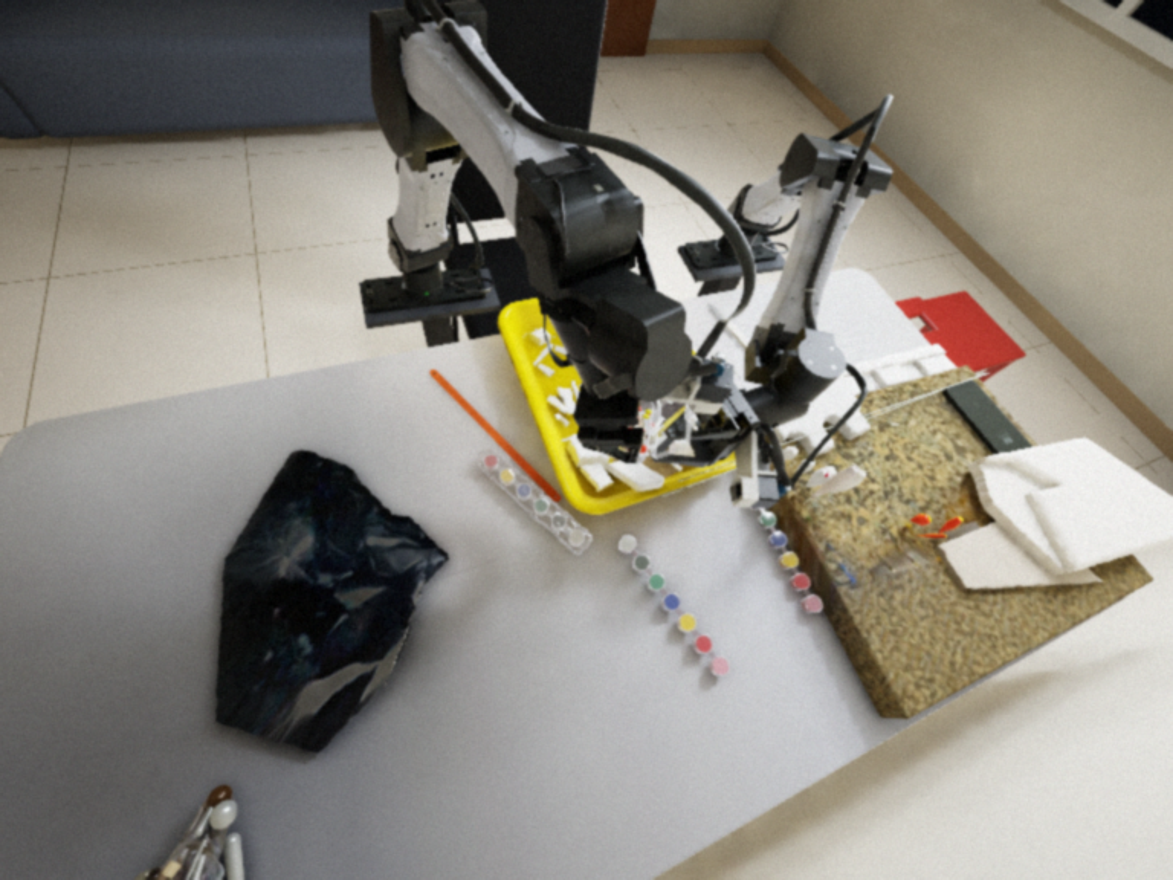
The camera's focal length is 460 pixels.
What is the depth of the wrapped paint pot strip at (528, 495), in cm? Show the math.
Physical span ≈ 20.4 cm
Endpoints: (479, 452), (586, 547)
Apparent span = √((586 - 479)² + (547 - 452)²) = 143 px
Distance from the camera = focal length × physical span / apparent span = 460 × 20.4 / 143 = 65.6 cm
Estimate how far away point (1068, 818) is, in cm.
46.8
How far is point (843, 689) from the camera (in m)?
0.610
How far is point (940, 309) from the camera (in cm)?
165.7
